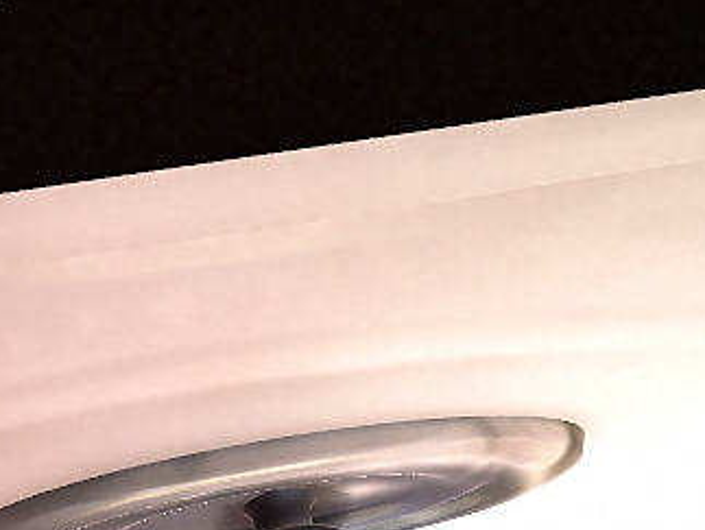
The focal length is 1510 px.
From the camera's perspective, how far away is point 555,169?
0.224 m

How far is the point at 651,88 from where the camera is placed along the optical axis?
0.447 m

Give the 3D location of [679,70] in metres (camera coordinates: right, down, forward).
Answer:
(0.095, -0.057, 0.451)

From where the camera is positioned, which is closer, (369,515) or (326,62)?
(369,515)

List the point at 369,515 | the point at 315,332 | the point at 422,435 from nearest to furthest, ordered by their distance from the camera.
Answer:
the point at 315,332 → the point at 422,435 → the point at 369,515

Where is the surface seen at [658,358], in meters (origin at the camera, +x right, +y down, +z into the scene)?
(0.054, 0.017, 0.276)

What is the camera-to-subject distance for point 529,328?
0.251 meters

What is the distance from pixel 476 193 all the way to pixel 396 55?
0.764ft

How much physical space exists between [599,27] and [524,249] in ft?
0.799

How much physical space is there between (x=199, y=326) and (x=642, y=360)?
89mm

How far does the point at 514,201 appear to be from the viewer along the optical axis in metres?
0.223

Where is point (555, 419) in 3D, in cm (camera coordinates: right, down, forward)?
(3.8, 2.9, 29.1)

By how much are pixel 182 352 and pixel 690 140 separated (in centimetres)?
8.3

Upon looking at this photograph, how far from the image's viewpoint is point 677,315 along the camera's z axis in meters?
0.259

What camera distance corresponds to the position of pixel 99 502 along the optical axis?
0.269 m

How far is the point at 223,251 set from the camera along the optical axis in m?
0.216

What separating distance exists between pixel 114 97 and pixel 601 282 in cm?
22.7

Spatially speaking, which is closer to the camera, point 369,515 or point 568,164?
point 568,164

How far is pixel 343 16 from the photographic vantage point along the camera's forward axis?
455 millimetres

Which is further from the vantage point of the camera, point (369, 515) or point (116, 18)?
point (116, 18)

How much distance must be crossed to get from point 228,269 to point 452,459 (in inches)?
3.19

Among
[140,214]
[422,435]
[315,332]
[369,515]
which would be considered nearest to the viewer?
[140,214]

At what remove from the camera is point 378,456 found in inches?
10.83
